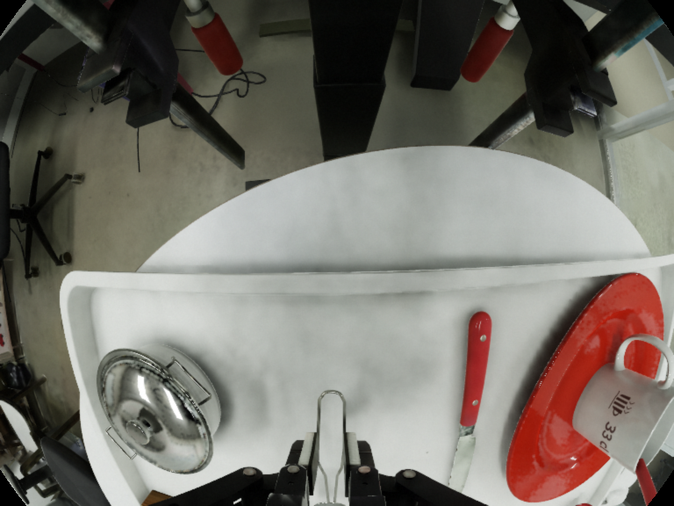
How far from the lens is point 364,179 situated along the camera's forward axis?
0.170 meters

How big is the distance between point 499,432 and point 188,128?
120.3cm

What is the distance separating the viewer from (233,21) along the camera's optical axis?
2.890ft

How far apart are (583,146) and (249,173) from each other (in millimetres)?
1524

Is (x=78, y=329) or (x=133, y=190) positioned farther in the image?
(x=133, y=190)

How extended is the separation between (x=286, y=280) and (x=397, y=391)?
0.356ft

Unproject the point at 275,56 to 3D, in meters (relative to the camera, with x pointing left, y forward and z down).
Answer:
(0.246, 0.887, -0.781)

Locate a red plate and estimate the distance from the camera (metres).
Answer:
[568, 457], 0.166 metres

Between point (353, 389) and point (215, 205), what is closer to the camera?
point (353, 389)

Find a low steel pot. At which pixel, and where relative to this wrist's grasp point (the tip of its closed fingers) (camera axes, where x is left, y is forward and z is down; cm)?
(165, 360), offset (10.7, 1.2, -4.3)

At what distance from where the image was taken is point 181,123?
0.894 m

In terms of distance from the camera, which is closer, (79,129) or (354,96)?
(354,96)

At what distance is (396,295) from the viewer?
17.0cm

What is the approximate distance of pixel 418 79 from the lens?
2.719 feet

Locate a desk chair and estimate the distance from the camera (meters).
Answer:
(30, 220), 0.774 meters

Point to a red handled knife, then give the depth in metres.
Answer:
(478, 322), 0.157 metres

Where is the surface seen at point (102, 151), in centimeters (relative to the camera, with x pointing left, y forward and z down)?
(109.5, 89.6, -47.3)

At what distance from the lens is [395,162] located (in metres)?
0.170

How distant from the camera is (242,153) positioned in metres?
0.226

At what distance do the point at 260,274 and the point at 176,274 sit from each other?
0.174ft

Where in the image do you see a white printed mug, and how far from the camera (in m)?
(606,395), 0.136 m

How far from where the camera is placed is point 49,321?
3.011ft
